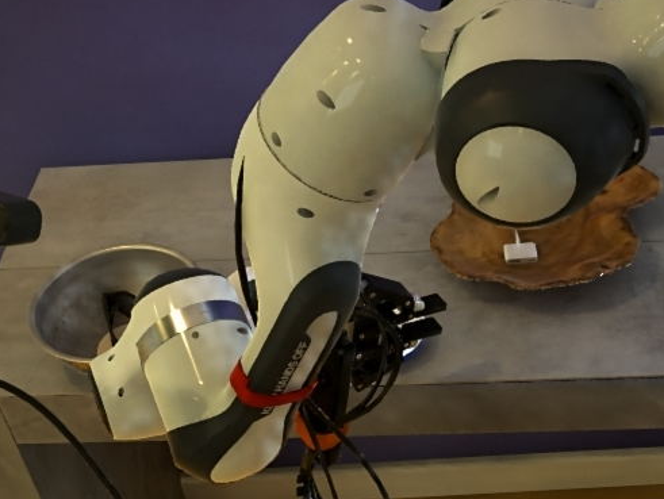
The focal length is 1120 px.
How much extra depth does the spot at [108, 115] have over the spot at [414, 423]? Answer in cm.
30
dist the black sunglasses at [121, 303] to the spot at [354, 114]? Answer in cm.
70
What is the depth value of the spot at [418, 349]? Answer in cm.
123
